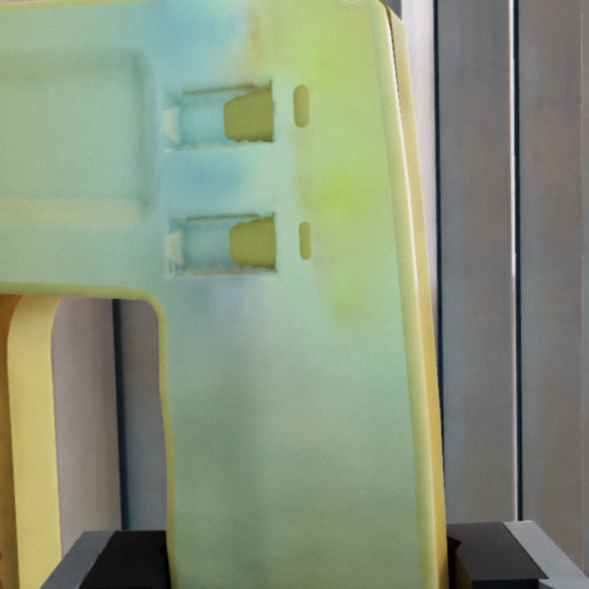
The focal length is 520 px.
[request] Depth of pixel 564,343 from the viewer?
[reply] Roughly 1272 millimeters
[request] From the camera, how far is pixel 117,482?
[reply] Roughly 675 millimeters
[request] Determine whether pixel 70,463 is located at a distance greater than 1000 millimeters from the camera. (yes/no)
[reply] No
